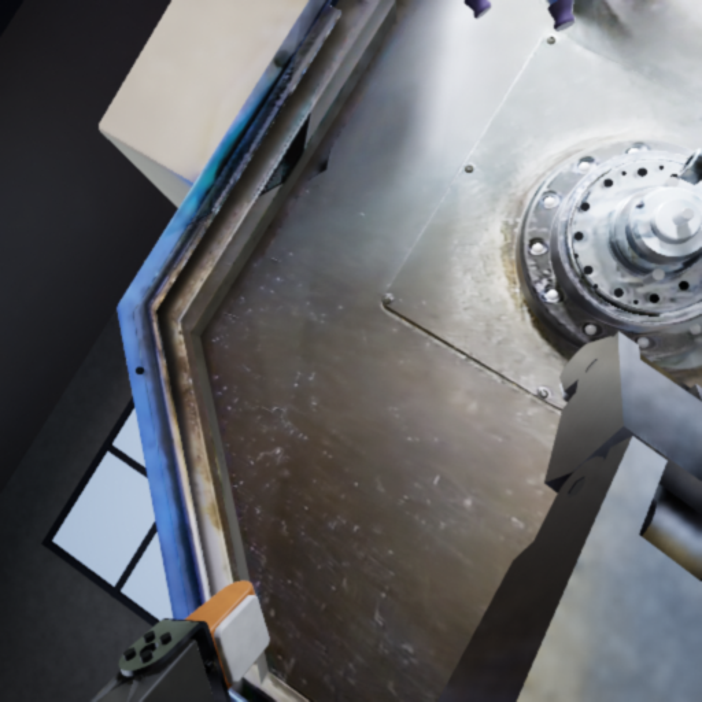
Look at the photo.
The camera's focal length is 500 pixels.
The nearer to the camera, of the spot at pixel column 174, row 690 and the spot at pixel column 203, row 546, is the spot at pixel column 174, row 690.
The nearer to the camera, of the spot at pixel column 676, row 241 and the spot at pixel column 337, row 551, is the spot at pixel column 676, row 241.
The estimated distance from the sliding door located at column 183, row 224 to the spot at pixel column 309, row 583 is 34.6 cm.
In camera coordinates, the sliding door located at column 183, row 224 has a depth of 45.0 cm.
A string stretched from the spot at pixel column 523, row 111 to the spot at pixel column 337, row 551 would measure 44.5 cm.
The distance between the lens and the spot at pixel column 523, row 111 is 46.9 cm.
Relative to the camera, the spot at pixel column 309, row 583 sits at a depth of 45.1 cm.
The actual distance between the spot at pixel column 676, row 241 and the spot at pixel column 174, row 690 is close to 40.7 cm.
